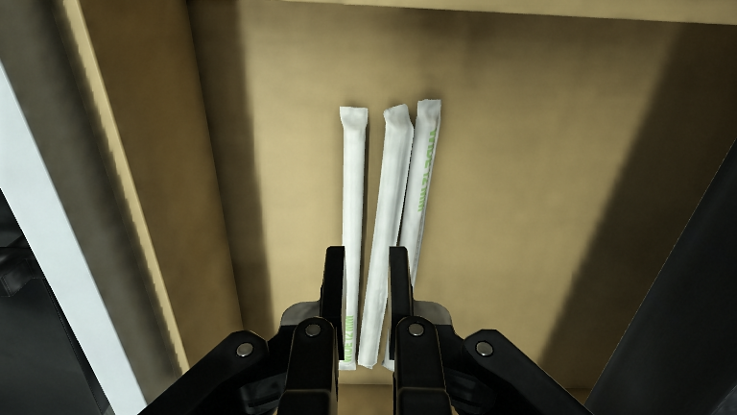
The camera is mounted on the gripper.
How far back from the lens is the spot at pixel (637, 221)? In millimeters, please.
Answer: The spot at pixel (637, 221) sits about 270 mm away.
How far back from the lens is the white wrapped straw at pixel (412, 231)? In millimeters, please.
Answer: The white wrapped straw at pixel (412, 231) sits about 257 mm away.
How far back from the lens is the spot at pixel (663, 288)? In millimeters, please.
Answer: The spot at pixel (663, 288) sits about 141 mm away.
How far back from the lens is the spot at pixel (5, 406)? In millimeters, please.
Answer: The spot at pixel (5, 406) sits about 308 mm away.
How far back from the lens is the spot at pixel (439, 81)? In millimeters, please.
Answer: The spot at pixel (439, 81) sits about 218 mm away.
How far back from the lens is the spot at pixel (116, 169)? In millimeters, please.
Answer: The spot at pixel (116, 169) sits about 153 mm away.
